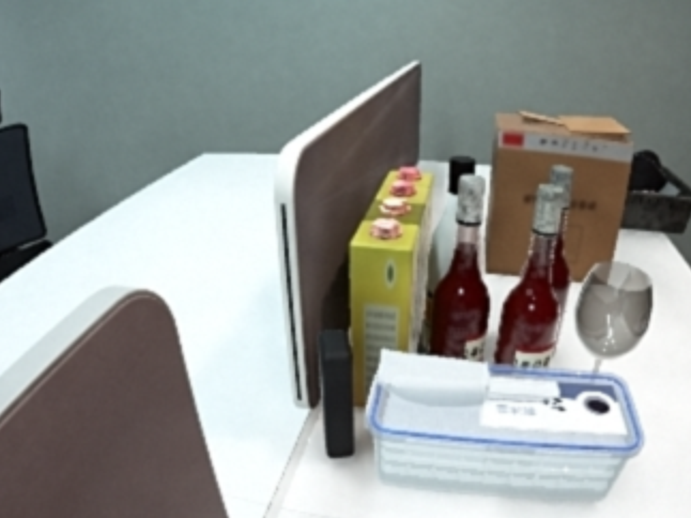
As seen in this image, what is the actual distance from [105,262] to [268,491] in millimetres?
755

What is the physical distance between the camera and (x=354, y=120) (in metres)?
0.68

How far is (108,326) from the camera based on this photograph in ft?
0.72

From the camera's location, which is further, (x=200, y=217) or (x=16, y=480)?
(x=200, y=217)

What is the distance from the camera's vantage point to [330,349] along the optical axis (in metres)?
0.52

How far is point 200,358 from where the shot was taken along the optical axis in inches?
29.91

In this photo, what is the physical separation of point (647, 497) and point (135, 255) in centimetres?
107.6

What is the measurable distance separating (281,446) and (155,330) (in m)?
0.39

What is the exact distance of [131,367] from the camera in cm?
24.0

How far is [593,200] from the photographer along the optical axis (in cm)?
87.1

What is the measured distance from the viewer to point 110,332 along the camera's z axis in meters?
0.22

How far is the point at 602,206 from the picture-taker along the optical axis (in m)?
0.87

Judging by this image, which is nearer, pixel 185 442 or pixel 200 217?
pixel 185 442

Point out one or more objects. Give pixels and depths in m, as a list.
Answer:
- clear plastic container [407, 448]: 0.478 m
- syrup bottle [518, 328]: 0.601 m
- black block [332, 352]: 0.512 m
- wine glass [606, 324]: 0.517 m

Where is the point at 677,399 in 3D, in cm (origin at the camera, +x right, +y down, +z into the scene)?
(49.1, 20.2, 62.7)

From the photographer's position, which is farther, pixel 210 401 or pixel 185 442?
pixel 210 401

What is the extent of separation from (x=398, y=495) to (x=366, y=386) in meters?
0.15

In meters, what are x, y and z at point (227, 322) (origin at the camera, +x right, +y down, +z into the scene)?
(-0.201, 0.107, 0.852)
